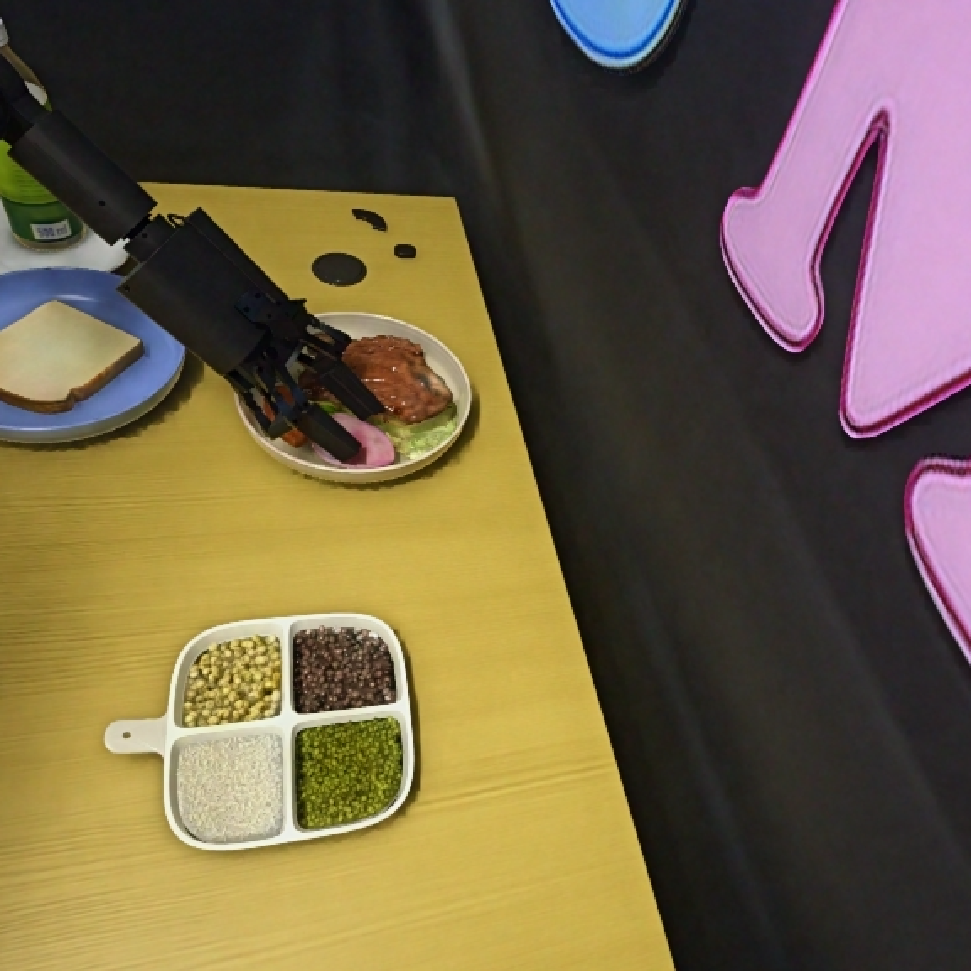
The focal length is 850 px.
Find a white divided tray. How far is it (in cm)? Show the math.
Pixel: (162, 737)
Endpoints: (242, 620), (274, 844)
Size in the image = sqrt((274 - 242)^2 + (844 - 620)^2) = 226 px
True size ≈ 16.1 cm
Distance from the camera = focal length * true size / size in the image = 850 * 16.1 / 226 = 60.6 cm
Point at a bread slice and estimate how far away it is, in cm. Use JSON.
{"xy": [29, 359], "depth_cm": 73.3}
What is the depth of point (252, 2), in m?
1.169
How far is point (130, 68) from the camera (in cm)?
123.6
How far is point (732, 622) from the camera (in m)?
0.609
